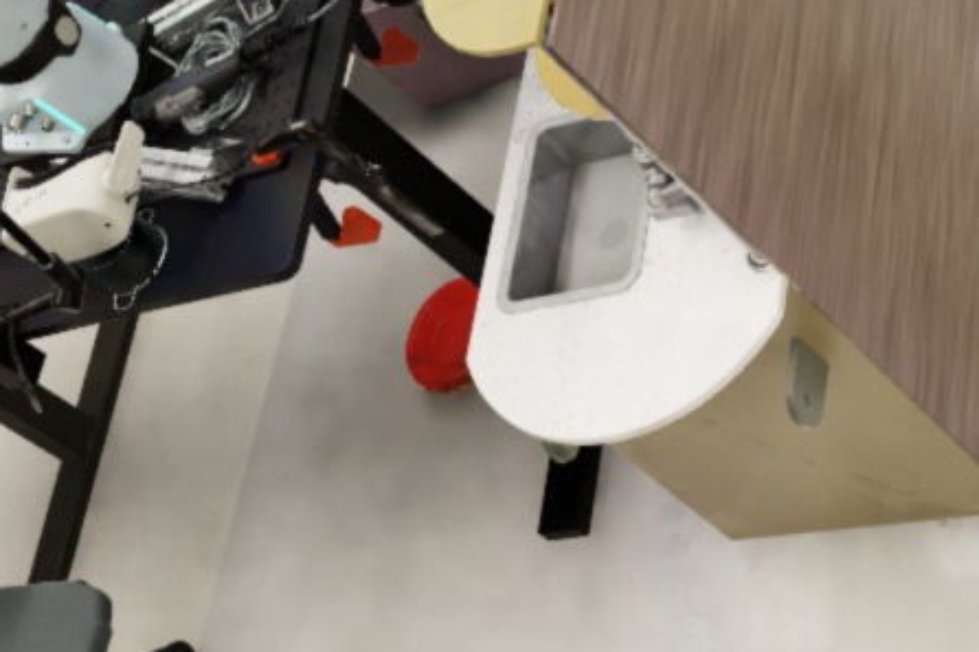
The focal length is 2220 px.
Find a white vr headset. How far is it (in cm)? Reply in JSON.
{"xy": [91, 185], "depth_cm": 247.8}
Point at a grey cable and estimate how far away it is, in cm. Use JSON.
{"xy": [200, 58], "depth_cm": 269.8}
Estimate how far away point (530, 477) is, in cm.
303.9
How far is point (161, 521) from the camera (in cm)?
347.9
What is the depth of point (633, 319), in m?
2.267
